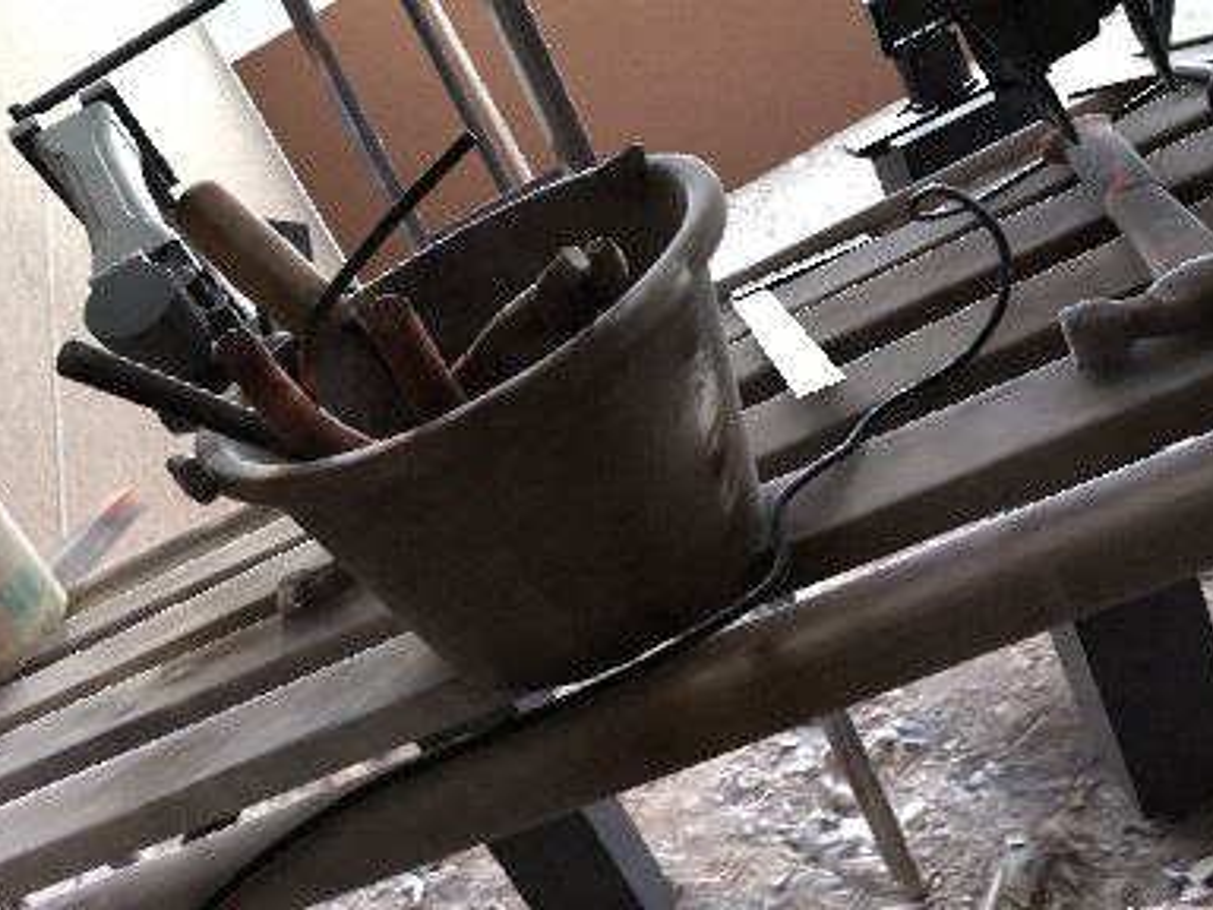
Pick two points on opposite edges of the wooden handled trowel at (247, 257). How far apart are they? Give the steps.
Physical size: about 3.6 cm
Edge pixels: (226, 281), (274, 229)
Size in the image = sqrt((274 - 226)^2 + (281 - 229)^2) = 71 px
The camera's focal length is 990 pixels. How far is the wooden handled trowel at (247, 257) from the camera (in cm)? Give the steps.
Depth = focal length * physical size / size in the image = 990 * 3.6 / 71 = 50.2 cm
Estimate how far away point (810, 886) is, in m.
1.390
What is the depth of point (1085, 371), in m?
0.439
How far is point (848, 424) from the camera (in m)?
0.515
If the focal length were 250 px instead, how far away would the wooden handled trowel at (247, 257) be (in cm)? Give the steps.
Depth = focal length * physical size / size in the image = 250 * 3.6 / 71 = 12.7 cm
